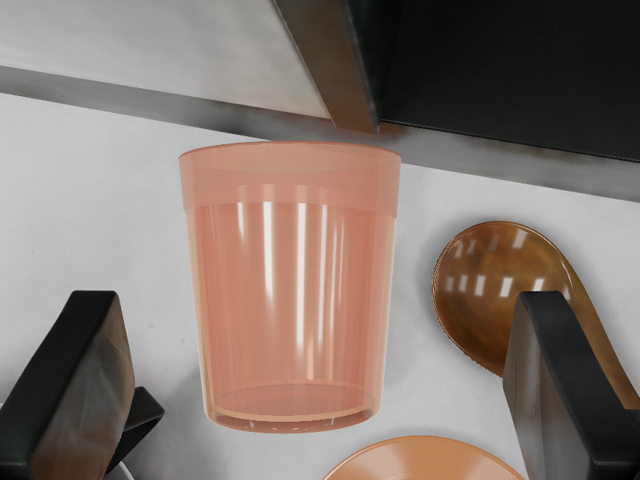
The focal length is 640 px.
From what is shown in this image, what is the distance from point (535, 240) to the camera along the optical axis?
226 millimetres

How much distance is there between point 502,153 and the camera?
0.664 feet

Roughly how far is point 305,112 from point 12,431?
110 millimetres

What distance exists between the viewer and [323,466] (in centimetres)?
24.1

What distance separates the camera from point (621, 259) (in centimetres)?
23.1

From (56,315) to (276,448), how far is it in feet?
0.347

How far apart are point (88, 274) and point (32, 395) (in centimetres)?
19.0

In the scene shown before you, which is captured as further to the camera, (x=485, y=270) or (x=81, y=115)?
(x=81, y=115)

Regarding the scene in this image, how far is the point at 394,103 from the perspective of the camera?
0.170m

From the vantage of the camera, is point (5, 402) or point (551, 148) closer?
point (5, 402)

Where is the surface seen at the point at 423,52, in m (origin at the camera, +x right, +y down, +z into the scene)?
(0.028, -0.050, 0.170)

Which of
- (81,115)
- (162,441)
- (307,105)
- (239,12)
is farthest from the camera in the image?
(81,115)

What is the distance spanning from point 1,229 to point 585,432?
0.259 metres

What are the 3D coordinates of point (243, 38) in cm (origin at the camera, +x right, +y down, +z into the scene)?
(-1.5, -3.9, 12.2)

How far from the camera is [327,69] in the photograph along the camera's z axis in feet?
0.412

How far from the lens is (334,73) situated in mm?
127

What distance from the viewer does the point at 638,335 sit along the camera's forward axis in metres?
0.228

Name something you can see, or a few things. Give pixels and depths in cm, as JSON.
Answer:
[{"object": "orange cup", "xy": [312, 300], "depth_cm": 18.4}]
